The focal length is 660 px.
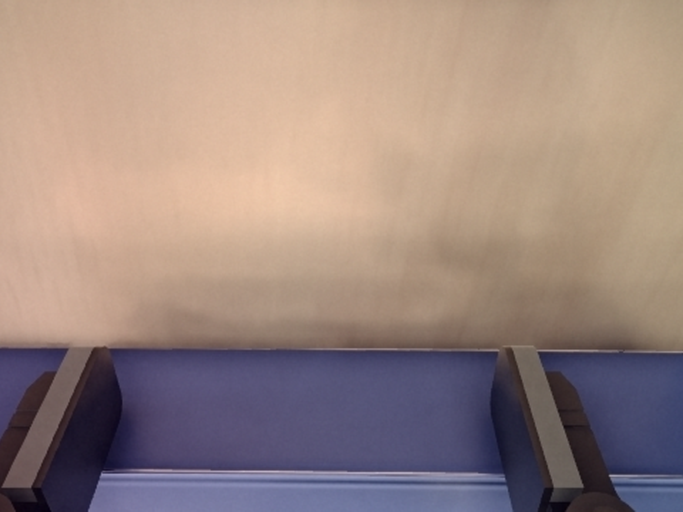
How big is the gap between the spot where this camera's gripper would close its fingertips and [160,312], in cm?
3.9

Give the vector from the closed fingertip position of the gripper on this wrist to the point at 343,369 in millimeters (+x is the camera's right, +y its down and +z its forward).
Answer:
(9, 5, 10)

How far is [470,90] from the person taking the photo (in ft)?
0.414

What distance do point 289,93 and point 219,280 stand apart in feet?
0.166

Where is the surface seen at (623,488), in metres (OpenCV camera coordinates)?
(0.060, 0.049, 0.140)

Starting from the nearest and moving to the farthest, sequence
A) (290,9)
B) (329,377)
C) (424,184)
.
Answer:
1. (290,9)
2. (424,184)
3. (329,377)

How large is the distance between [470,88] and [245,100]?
0.043 m

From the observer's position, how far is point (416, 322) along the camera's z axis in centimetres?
16.3

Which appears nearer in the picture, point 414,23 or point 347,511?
point 414,23

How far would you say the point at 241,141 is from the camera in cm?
13.4

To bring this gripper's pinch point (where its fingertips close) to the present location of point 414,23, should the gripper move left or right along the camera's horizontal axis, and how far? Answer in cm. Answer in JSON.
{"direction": "right", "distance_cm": 2.1}

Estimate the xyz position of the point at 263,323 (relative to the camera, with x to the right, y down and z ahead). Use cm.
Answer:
(-1.9, 1.7, 16.4)

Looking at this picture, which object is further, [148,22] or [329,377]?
[329,377]

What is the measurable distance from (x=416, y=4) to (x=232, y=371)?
9.5cm

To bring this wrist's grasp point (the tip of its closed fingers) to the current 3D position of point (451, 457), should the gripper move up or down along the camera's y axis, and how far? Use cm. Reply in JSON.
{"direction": "down", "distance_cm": 2.1}

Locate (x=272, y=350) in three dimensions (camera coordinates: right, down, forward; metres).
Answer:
(-0.018, 0.024, 0.168)

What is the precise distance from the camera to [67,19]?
11.9cm

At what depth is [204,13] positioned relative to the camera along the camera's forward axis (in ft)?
0.388

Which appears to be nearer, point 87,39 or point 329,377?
point 87,39

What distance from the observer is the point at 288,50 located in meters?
0.122

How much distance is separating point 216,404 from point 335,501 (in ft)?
0.115

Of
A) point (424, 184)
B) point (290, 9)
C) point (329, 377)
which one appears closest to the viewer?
point (290, 9)

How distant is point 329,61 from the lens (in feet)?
0.404

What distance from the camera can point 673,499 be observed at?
5.61 inches

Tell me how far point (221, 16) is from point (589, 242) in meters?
0.092

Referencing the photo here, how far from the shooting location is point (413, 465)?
0.142 metres
